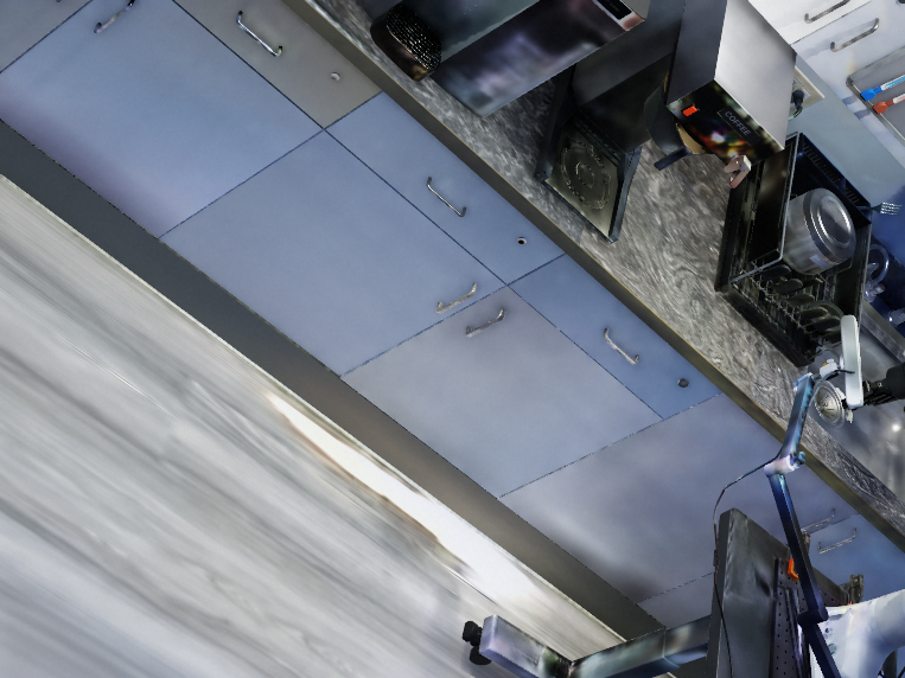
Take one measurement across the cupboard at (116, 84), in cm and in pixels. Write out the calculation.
True span ≈ 45.3 cm
Opposite edges: (52, 29), (235, 186)
Span in pixels = sqrt((235 - 52)^2 + (186 - 29)^2) = 241 px
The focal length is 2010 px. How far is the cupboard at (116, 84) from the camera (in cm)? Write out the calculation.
Distance = focal length * true span / span in pixels = 2010 * 45.3 / 241 = 377.8 cm
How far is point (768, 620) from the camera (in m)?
4.132
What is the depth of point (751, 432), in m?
4.296
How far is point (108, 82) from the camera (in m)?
3.742
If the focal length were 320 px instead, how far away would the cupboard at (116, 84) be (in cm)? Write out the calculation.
Distance = focal length * true span / span in pixels = 320 * 45.3 / 241 = 60.1 cm
